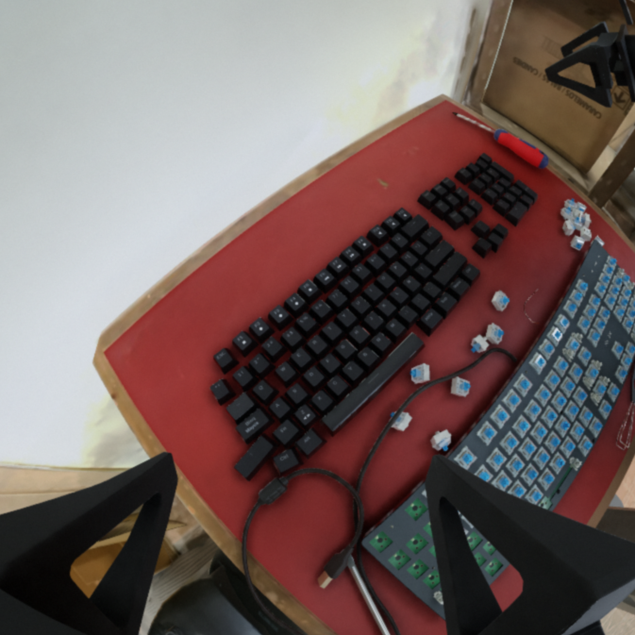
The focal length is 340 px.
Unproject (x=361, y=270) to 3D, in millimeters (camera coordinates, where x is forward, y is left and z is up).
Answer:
(321, -43, 45)

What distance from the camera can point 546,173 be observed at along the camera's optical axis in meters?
0.395

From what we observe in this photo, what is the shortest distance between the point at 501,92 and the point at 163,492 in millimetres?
766

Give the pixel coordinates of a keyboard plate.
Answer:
(538, 456)

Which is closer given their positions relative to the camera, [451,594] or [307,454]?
[451,594]

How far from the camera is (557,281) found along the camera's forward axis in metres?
0.327

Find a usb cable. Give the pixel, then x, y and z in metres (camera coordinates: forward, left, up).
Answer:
[335,563], at (0.221, -0.018, -0.197)

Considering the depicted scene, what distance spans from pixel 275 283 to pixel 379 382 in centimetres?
13.8

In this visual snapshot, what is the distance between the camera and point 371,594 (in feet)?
0.718

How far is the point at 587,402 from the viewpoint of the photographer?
0.256m

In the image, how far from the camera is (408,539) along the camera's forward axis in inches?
8.75

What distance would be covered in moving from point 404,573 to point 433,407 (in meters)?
0.146

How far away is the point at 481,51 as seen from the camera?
43.5 cm

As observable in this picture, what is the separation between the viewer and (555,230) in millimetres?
355

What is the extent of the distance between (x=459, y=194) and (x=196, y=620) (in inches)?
33.77

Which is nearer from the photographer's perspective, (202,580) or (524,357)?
(524,357)

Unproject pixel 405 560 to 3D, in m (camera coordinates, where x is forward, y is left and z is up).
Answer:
(0.219, -0.075, -0.196)

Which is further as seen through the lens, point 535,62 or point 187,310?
point 535,62

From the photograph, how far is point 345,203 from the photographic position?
0.366 metres
